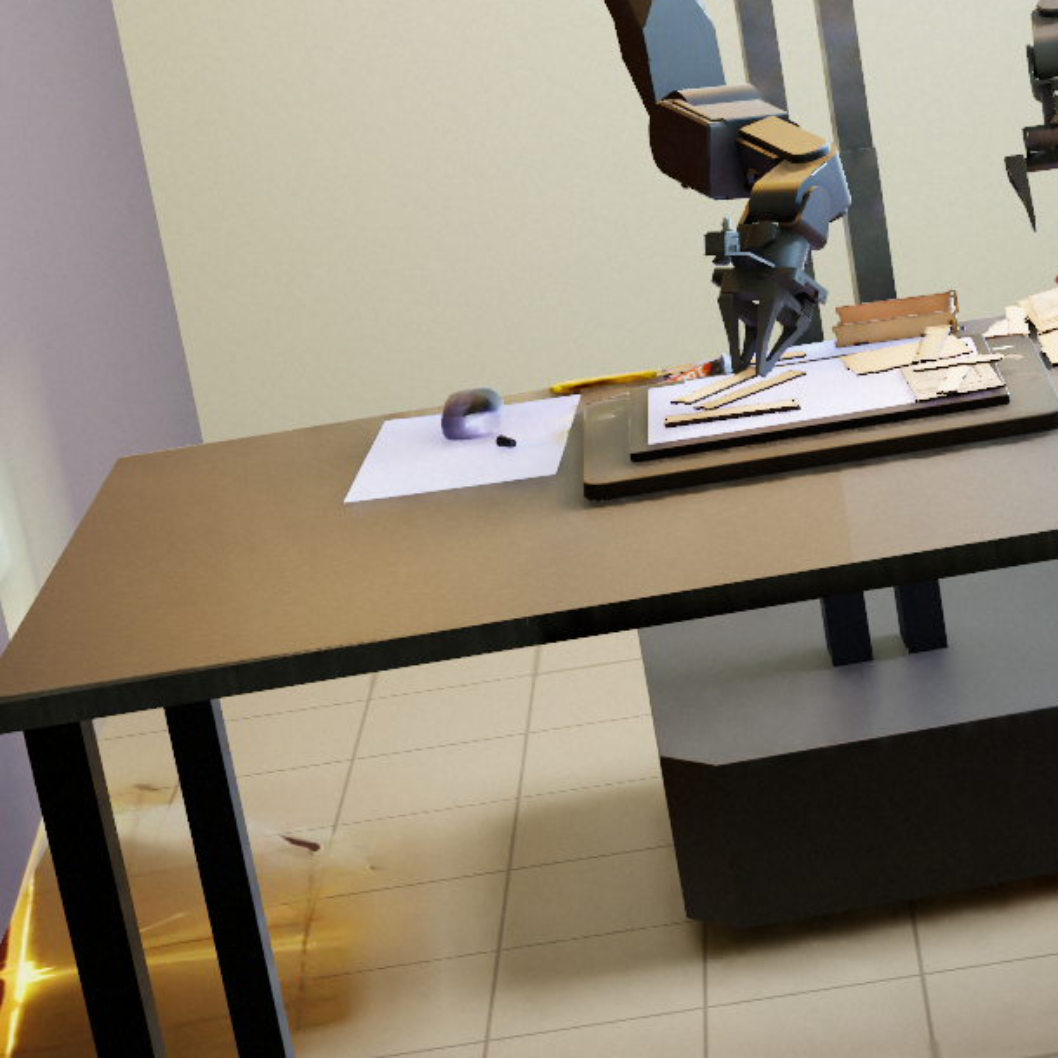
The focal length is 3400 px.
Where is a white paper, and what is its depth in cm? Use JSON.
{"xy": [537, 424], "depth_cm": 349.3}
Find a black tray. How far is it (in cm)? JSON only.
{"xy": [1027, 398], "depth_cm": 325.9}
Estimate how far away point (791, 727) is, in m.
4.02
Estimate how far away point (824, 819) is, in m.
3.97
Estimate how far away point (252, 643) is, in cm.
292.8
